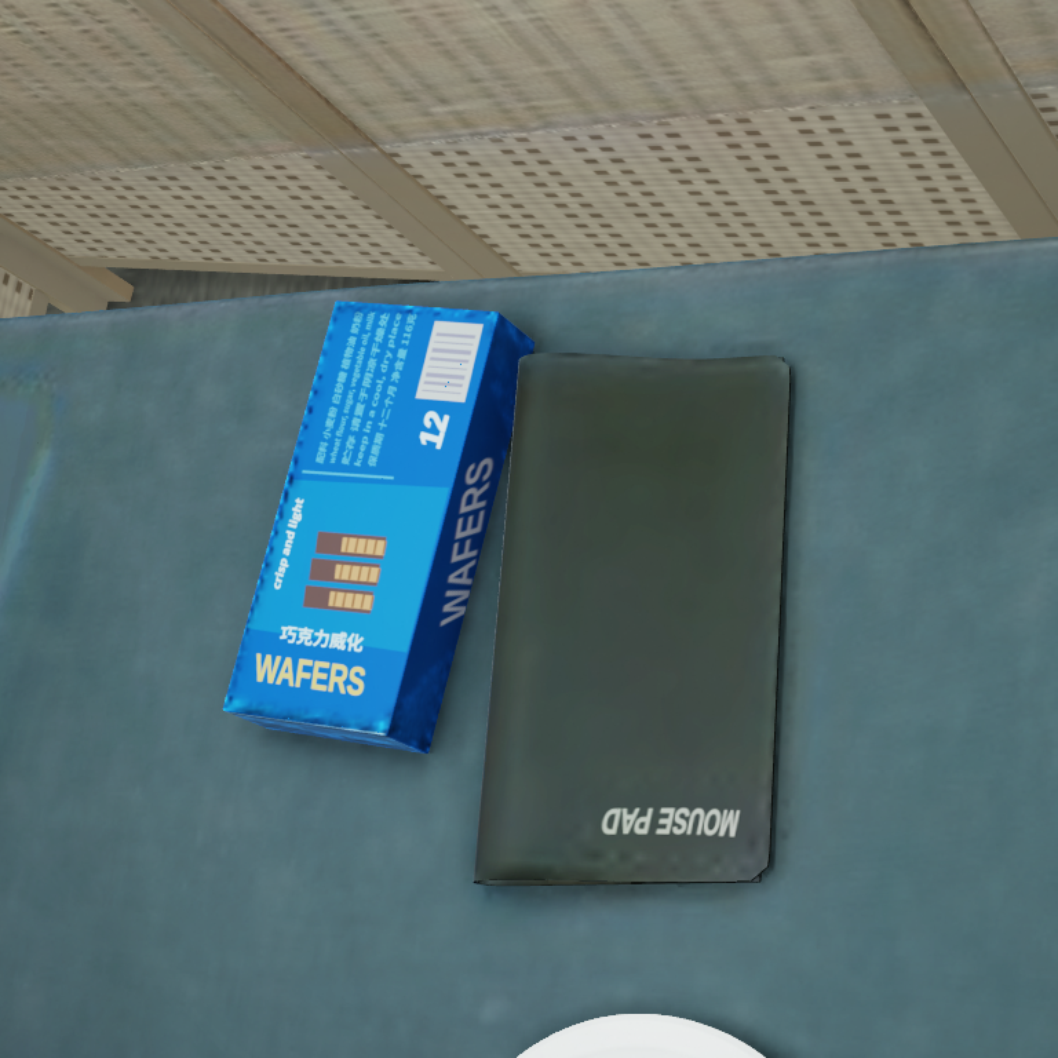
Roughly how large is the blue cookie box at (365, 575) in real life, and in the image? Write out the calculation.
Actual size: about 21.7 cm
Edges: (323, 738), (435, 307)
Size in pixels = sqrt((435 - 323)^2 + (738 - 307)^2) = 445 px
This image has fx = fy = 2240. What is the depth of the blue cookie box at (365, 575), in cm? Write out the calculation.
Depth = focal length * actual size / size in pixels = 2240 * 21.7 / 445 = 109.2 cm
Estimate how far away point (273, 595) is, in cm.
108.5
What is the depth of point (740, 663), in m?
1.000
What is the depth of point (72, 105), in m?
1.774
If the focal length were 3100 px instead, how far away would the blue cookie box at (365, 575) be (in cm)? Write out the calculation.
Depth = focal length * actual size / size in pixels = 3100 * 21.7 / 445 = 151.2 cm
